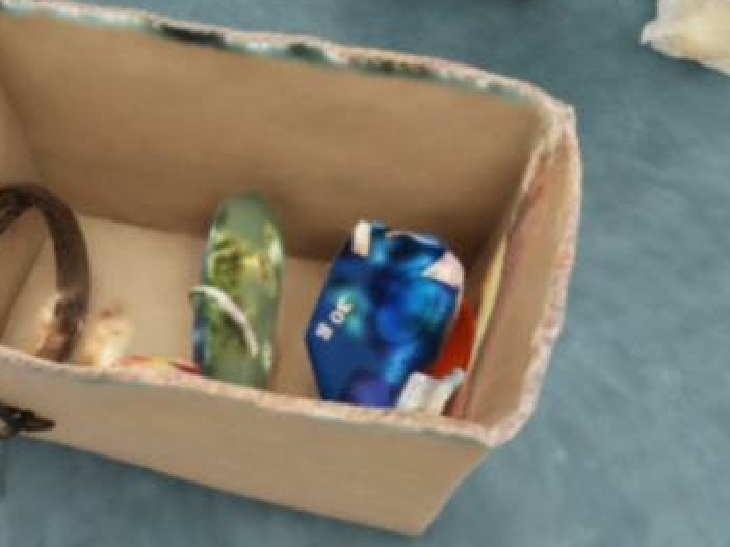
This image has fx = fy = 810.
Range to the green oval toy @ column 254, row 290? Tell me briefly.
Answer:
329 millimeters.
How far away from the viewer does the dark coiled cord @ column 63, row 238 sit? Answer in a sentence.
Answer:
I'd estimate 383 millimeters.
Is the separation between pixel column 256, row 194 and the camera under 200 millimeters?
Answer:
nope
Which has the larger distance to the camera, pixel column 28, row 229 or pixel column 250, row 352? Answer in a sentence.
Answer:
That would be pixel column 28, row 229.
